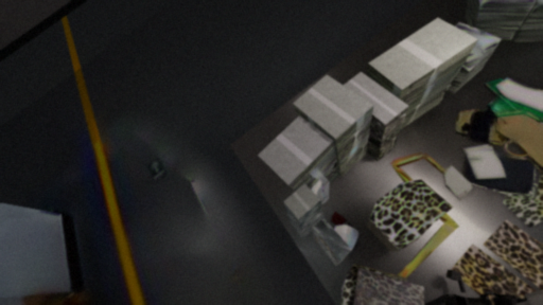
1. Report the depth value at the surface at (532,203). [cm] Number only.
82.8
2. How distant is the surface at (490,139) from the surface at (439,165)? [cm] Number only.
21.8
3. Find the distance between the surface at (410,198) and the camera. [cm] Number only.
72.6
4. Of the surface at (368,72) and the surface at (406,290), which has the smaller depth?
surface at (406,290)
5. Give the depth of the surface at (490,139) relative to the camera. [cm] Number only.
94.4
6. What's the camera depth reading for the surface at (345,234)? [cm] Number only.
82.7
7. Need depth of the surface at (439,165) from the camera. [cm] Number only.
96.0
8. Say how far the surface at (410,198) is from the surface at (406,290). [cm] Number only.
29.8
